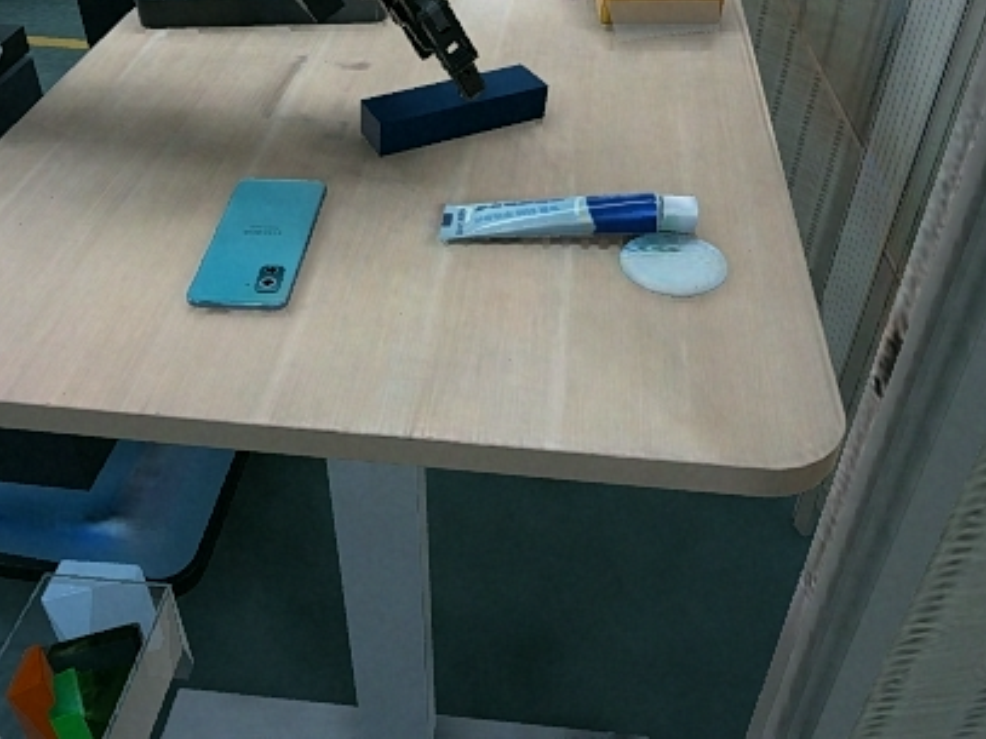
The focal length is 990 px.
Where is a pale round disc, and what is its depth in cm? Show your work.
Position in the image: (652, 260)
Endpoints: (620, 264), (726, 264)
Size in pixels = 726 − 620 = 106 px
Real size ≈ 7.7 cm
Distance = focal length × real size / size in pixels = 990 × 7.7 / 106 = 71.9 cm
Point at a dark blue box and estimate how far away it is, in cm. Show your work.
Position in the image: (415, 110)
Endpoints: (361, 130), (547, 85)
Size in pixels = √((547 − 361)² + (130 − 85)²) = 191 px
Real size ≈ 17.1 cm
Distance = focal length × real size / size in pixels = 990 × 17.1 / 191 = 88.6 cm
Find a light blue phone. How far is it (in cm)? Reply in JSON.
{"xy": [277, 248], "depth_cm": 72.9}
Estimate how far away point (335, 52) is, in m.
1.027
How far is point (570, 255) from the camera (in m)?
0.733
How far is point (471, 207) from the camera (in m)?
0.776
